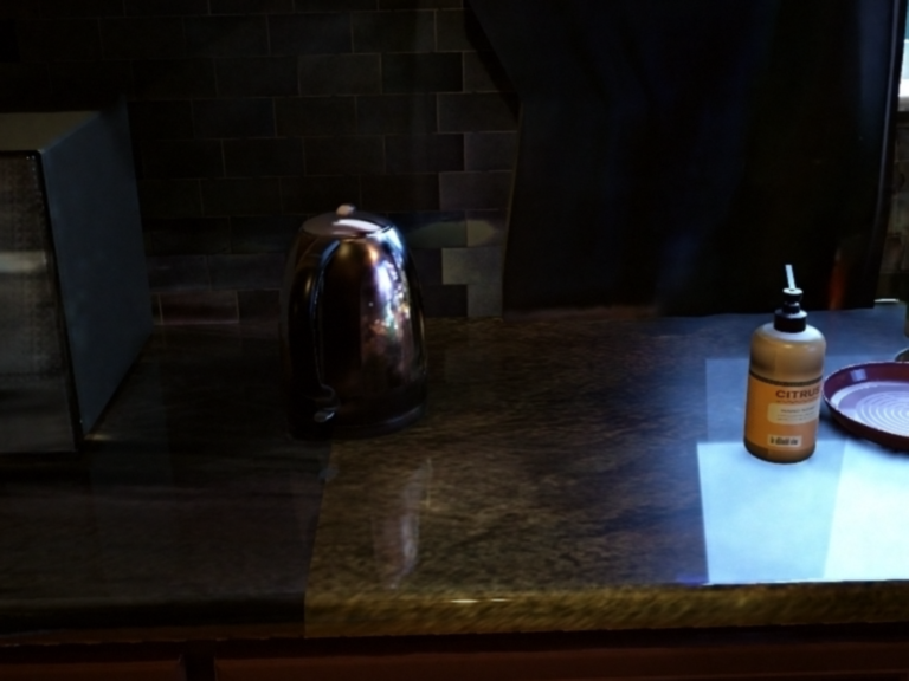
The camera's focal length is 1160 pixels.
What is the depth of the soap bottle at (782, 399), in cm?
110.7
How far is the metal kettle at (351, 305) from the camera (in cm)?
115.0
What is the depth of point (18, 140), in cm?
107.6
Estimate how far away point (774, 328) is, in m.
1.069
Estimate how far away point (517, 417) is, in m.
1.202
